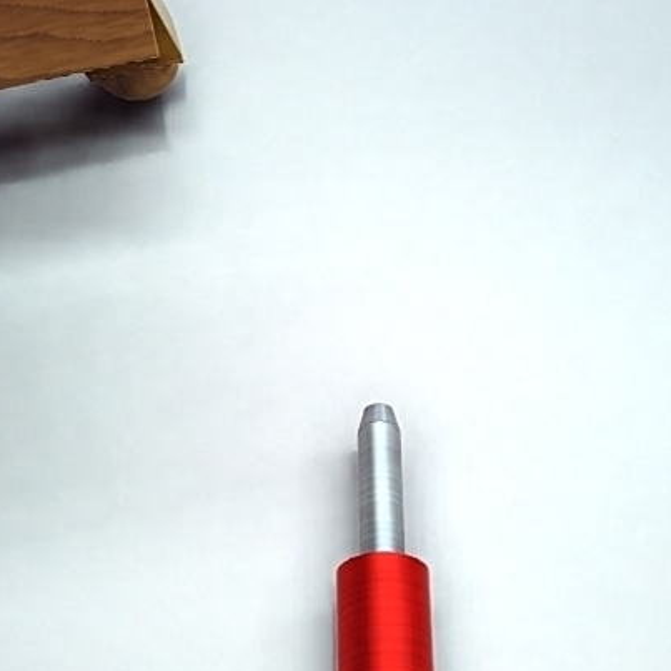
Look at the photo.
### Am I right that the peg at pixel (370, 583) is closer to the camera than the spot at (242, 308), or not?
yes

### Estimate the true distance between the peg at pixel (370, 583) and the spot at (242, 308). No need to be exact.
6 cm

### Depth estimate for the spot at (250, 240), please. No need to be exact.
20 cm

### What depth would a depth sensor at the camera report for the spot at (453, 410)? No need to be exact.
18 cm

### Work out how far the spot at (197, 561) is from the camera's viewpoint. No need to be exact.
16 cm

